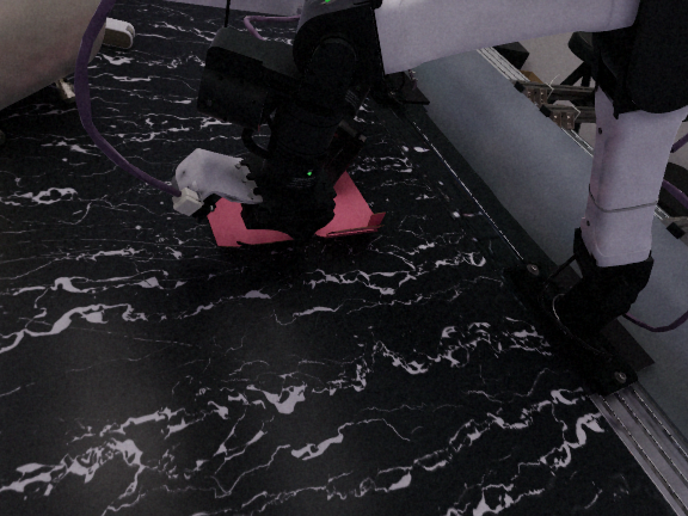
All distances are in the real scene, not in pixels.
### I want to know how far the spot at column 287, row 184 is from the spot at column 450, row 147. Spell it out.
Five hundred five millimetres

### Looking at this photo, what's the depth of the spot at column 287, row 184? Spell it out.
Four hundred forty-six millimetres

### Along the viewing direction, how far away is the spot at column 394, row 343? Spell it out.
Five hundred twenty millimetres

